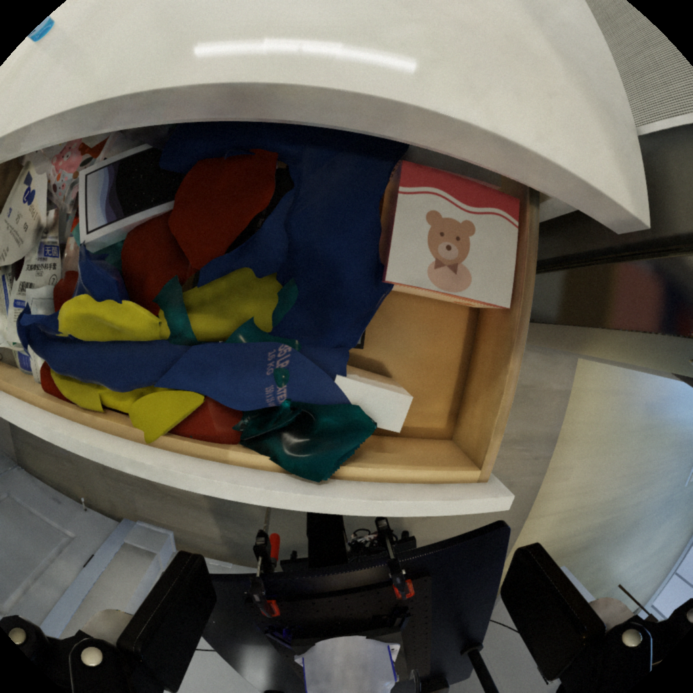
distance the red sheet near <204, 199> to the dark teal sheet near <326, 445>: 10 inches
line length the dark blue sheet near <344, 181> to the small white box near <371, 386>: 7 inches
the white picture box near <103, 222> → the spot at <423, 673> length: 42 inches
closest to lens, the spot at <423, 673> or the yellow strip near <232, 308>: the yellow strip near <232, 308>
camera-to-spot at <494, 329> distance: 12 inches
the dark blue sheet near <344, 181> distance from viewpoint: 10 inches
